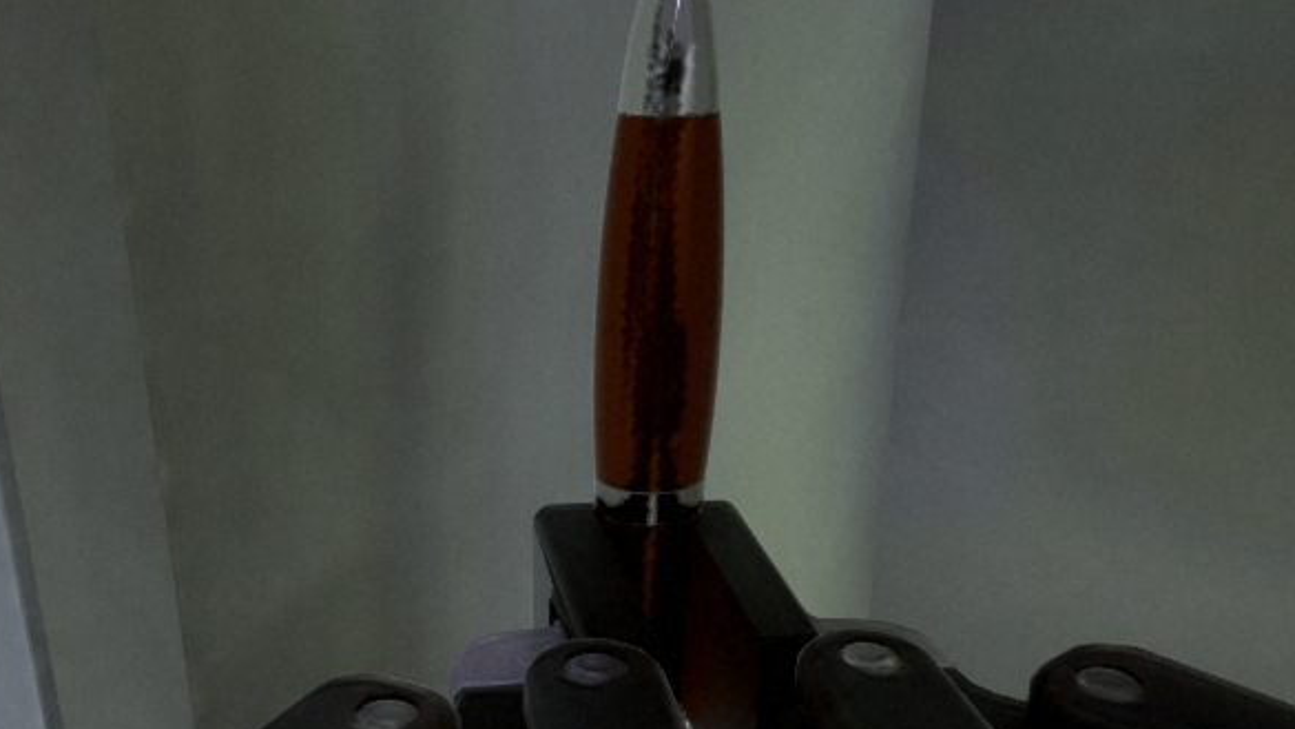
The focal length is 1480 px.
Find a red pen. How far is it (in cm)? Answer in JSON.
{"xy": [640, 426], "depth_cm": 15.3}
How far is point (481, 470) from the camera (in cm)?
19.4
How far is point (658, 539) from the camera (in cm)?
15.9
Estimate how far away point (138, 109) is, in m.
0.124
